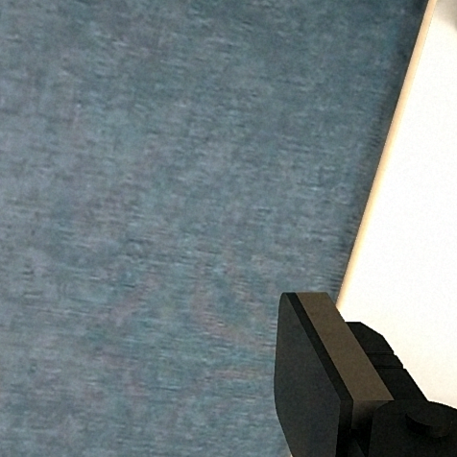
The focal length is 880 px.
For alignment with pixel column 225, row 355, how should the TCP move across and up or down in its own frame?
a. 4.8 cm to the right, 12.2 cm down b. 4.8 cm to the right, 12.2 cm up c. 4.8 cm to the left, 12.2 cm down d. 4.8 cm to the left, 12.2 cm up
a. 4.8 cm to the right, 12.2 cm down
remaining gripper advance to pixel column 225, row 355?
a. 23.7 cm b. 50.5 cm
a. 23.7 cm
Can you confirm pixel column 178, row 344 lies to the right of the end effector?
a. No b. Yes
b. Yes
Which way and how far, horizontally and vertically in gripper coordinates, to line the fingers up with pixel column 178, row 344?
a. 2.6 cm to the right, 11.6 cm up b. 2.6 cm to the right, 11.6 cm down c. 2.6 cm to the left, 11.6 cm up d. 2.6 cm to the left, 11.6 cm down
b. 2.6 cm to the right, 11.6 cm down
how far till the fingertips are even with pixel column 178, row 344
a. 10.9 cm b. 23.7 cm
b. 23.7 cm
